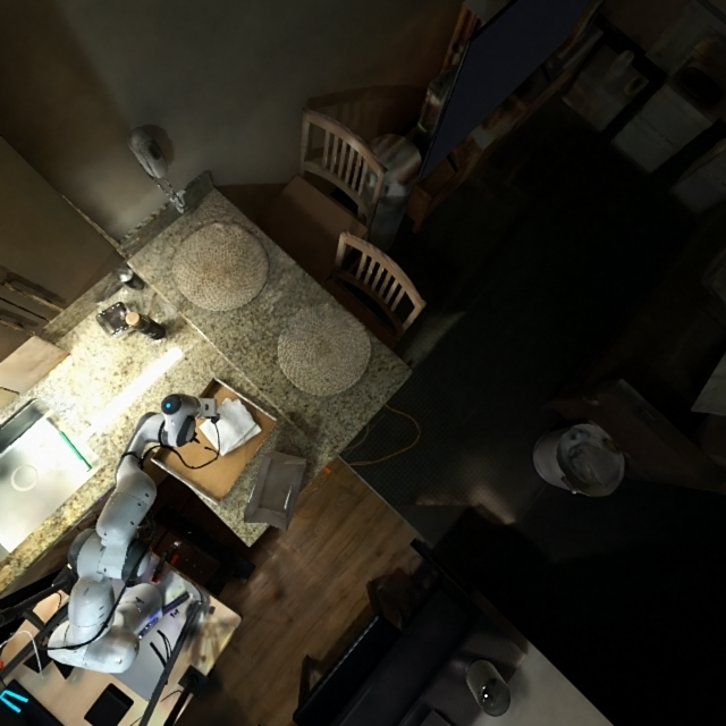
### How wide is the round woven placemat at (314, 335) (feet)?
1.2 feet.

